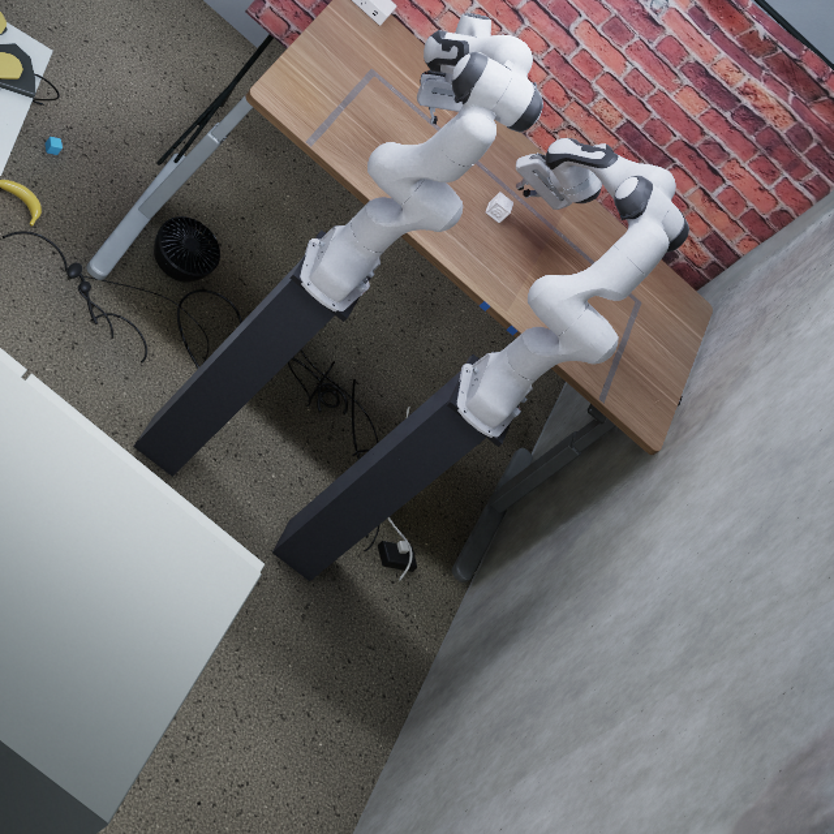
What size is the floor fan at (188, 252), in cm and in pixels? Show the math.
Physical span ≈ 20.5 cm
Edges: (161, 225), (209, 273)
Apparent span = √((209 − 161)² + (273 − 225)²) = 68 px
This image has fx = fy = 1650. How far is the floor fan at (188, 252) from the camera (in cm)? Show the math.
Depth = focal length × physical span / apparent span = 1650 × 20.5 / 68 = 497.4 cm
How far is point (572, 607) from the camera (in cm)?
424.0
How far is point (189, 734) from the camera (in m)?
4.282
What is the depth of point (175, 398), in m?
4.573
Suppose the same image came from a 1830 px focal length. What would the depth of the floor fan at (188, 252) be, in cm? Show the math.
Depth = focal length × physical span / apparent span = 1830 × 20.5 / 68 = 551.7 cm
